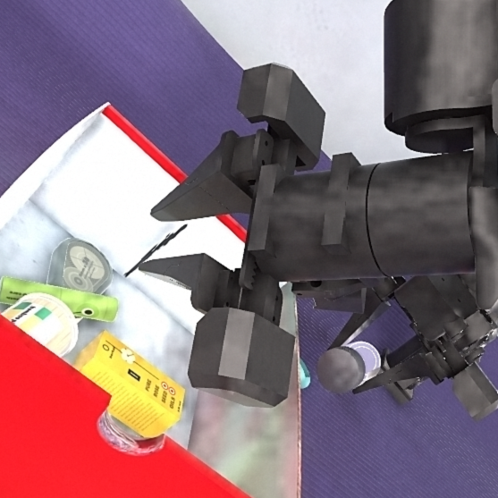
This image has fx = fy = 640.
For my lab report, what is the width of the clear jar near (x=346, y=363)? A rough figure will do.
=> 4 centimeters.
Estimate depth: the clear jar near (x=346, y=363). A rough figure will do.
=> 53 centimeters.
